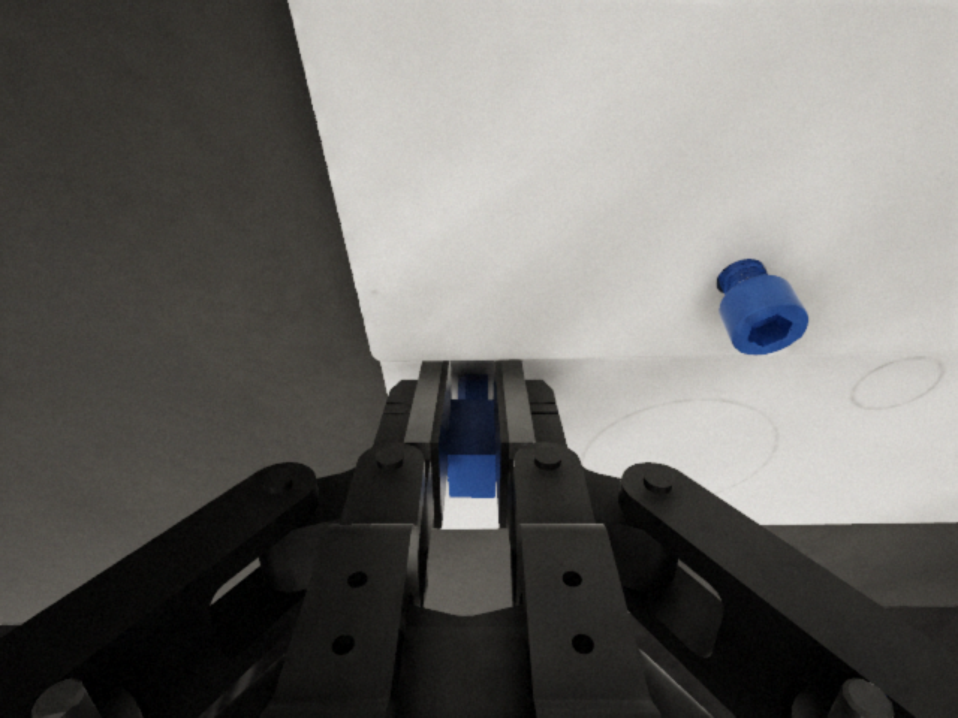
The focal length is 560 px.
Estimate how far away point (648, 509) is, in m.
0.089
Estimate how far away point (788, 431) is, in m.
0.171
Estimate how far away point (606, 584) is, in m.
0.070
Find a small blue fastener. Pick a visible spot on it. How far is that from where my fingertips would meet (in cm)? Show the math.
Where the fingertips would meet: at (471, 407), depth ≈ 13.8 cm
Small blue fastener: at (770, 320), depth ≈ 10.3 cm
Forward = object depth − fingertip depth = 10.3 − 13.8 = -3.5 cm
Right of the fingertips ≈ 5.5 cm
Down from the fingertips ≈ -1.9 cm
Distance = √(forward² + right² + down²) = √((-3.5)² + 5.5² + (-1.9)²) = 6.8 cm
